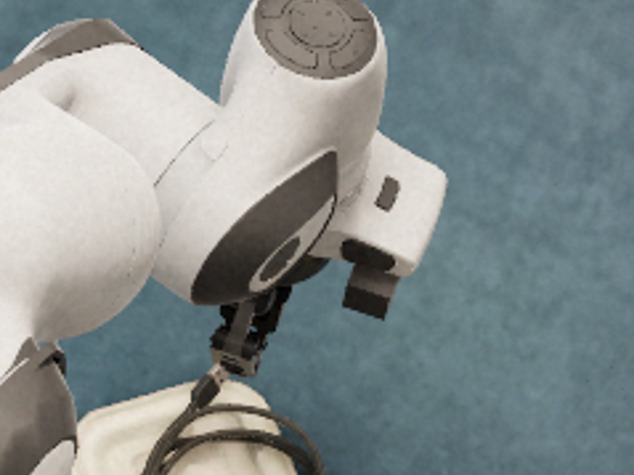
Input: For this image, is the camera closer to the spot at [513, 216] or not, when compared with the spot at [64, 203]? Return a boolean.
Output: False
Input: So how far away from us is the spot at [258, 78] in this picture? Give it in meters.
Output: 4.06
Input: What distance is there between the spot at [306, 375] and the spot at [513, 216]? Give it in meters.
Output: 0.17
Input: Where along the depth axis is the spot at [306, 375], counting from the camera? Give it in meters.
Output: 4.54
